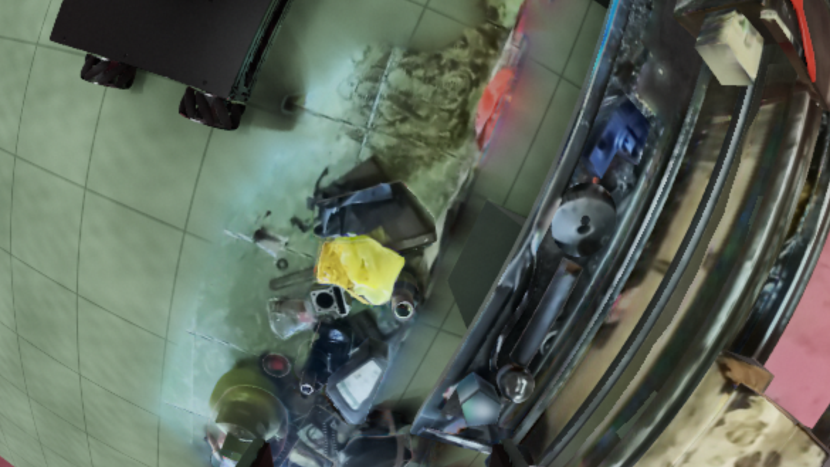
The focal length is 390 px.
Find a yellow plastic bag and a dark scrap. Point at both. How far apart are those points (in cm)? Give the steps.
Yellow plastic bag: at (355, 260), depth ~ 95.5 cm
Dark scrap: at (346, 219), depth ~ 94.5 cm
Offset in the image plane ~ 10.3 cm
Depth offset = 95.5 - 94.5 = 1.0 cm
Straight-line distance = sqrt(offset in the image plane**2 + depth offset**2) = sqrt(10.3**2 + 1.0**2) = 10.3 cm
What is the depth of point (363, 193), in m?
0.927
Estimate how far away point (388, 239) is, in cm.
97.0
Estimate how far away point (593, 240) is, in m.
0.472
